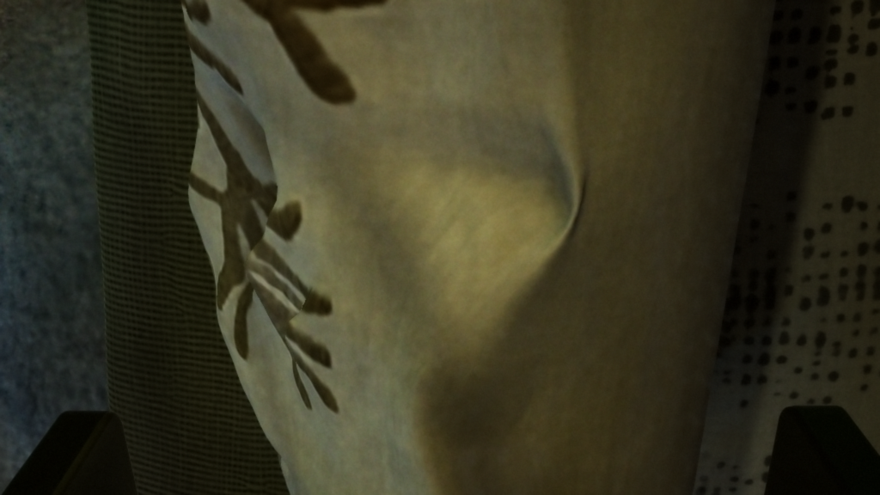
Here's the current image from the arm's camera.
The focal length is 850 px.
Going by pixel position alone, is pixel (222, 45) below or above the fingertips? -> above
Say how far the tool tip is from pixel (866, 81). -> 254 mm
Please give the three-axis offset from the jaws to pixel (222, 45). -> 31 mm to the left, 53 mm up and 8 mm forward
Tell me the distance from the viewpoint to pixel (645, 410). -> 137 mm
